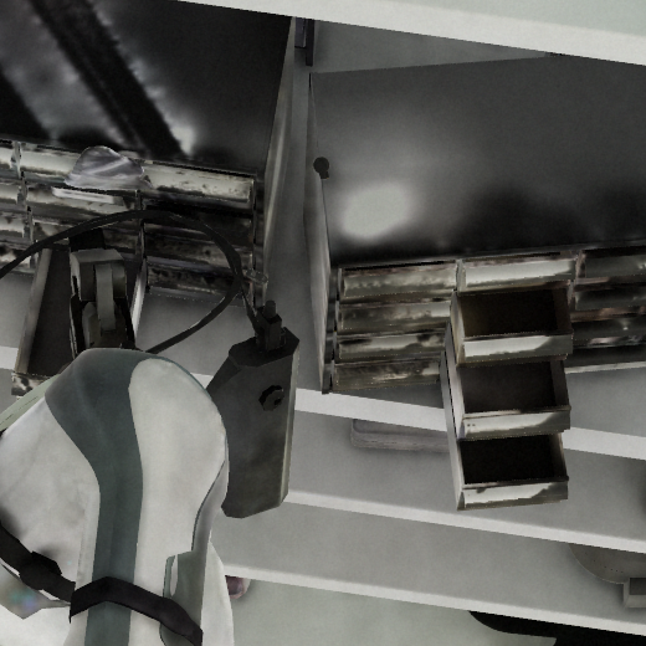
Need depth of the surface at (302,347) from the camera. Tell me briefly.
=> Roughly 1.51m.
How far into the scene is the surface at (175,106), counting from the camera? Tell me briefly.
=> 1.36m.
Who is nearer to the camera, the surface at (196,468) or the surface at (523,364)? Tell me briefly.
=> That would be the surface at (196,468).
How far off is the surface at (509,611) from whoever took this picture? Tell me briefly.
=> The camera is 1.92m from the surface at (509,611).
Determine whether the surface at (266,95) is positioned at a distance of less than 3m from the camera. Reply YES or NO.
=> YES
What's the range from the camera to the surface at (541,224)? Tell me briefly.
=> 1.33m.
how far apart the surface at (266,95) and the surface at (175,106)
Tell me briefly.
=> Somewhere around 0.05m.
